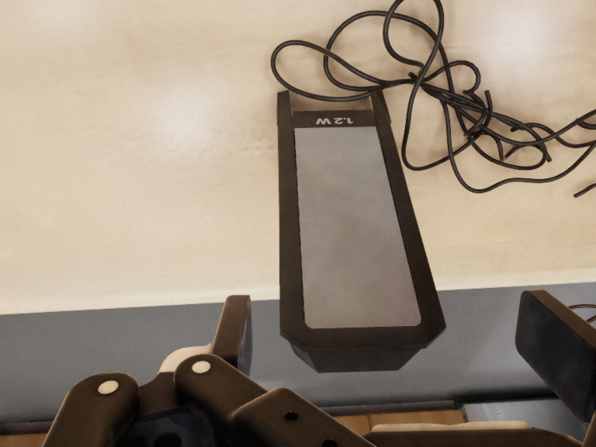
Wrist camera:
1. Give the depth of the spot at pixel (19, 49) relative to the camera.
Maybe 10.6 in.
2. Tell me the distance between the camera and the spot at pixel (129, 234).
The camera is 14.3 in from the spot at pixel (129, 234).
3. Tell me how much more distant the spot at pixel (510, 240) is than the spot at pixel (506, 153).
By about 2.2 in.
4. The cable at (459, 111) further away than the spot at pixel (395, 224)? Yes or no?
Yes.
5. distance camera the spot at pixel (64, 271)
It's 15.3 in away.
